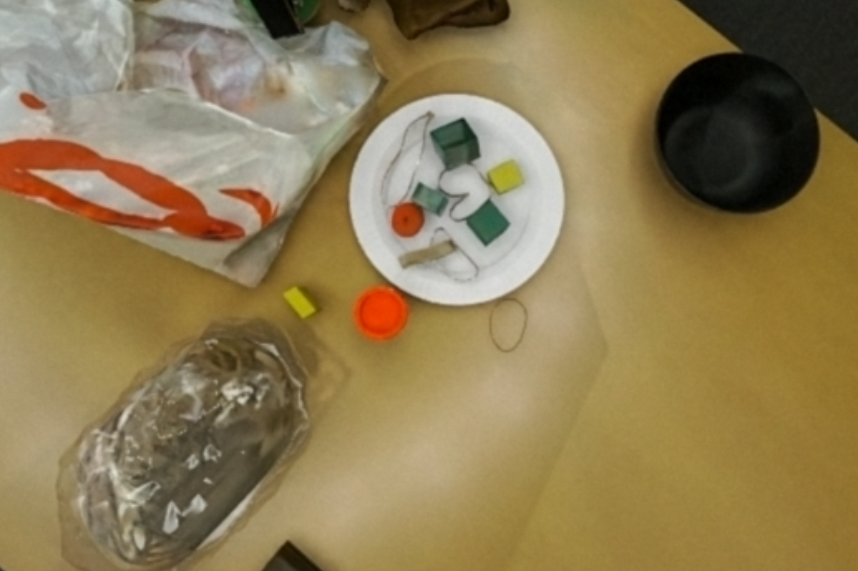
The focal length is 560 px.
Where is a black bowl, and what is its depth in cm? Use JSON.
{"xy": [719, 131], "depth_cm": 63.1}
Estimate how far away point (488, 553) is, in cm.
58.2
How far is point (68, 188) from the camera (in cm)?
45.5
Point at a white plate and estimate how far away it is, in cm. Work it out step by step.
Pixel: (513, 259)
Opposite edges: (350, 199), (563, 199)
Span in the image = 563 - 350 = 213 px
Real span ≈ 22.5 cm
Depth = focal length · real span / span in the image = 560 · 22.5 / 213 = 59.2 cm
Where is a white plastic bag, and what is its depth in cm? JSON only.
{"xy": [163, 85], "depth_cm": 59.6}
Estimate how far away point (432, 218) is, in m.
0.60
